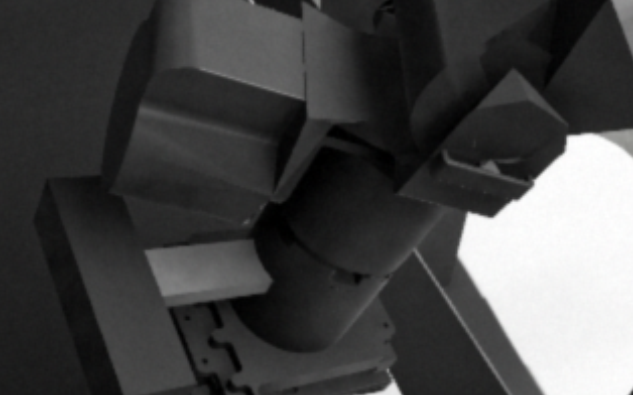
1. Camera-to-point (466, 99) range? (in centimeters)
The camera is 23.2 cm from point (466, 99).
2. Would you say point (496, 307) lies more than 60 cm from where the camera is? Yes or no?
Yes.
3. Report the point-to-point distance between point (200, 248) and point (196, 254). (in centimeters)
Estimated: 0.4 cm.
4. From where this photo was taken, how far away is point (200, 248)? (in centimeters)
It's 31.7 cm away.
